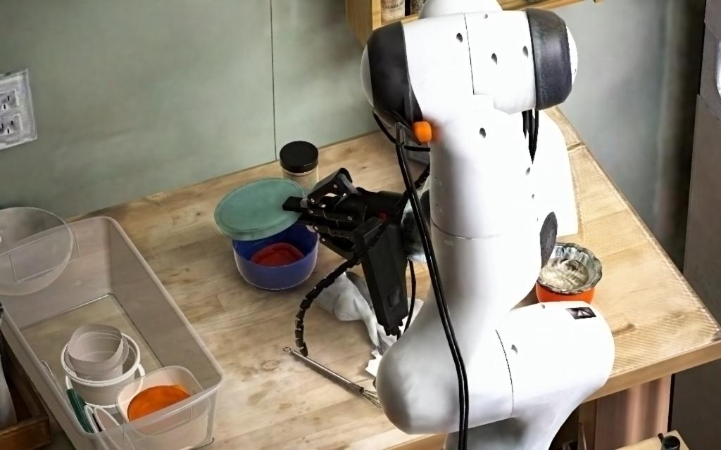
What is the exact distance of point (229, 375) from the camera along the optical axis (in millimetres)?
3372

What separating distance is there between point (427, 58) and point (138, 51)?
76.9 cm

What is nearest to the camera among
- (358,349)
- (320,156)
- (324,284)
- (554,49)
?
(554,49)

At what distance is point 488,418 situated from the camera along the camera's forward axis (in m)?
2.888

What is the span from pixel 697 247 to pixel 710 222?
7.9 centimetres

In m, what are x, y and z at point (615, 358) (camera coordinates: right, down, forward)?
(0.310, 0.163, 3.376)

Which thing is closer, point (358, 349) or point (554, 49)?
point (554, 49)

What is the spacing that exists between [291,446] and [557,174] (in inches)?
19.86

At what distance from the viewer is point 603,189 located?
141.74 inches

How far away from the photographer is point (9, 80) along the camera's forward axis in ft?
11.142

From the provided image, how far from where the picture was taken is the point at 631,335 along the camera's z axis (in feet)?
11.169

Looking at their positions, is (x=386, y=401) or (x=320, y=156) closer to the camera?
(x=386, y=401)

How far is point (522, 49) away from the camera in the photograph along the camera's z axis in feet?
9.110

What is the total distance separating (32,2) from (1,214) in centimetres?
31.9

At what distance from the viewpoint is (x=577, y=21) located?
3742 millimetres

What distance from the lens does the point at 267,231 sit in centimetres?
337.4

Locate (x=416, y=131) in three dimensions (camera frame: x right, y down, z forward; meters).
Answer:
(0.056, -0.093, 2.767)
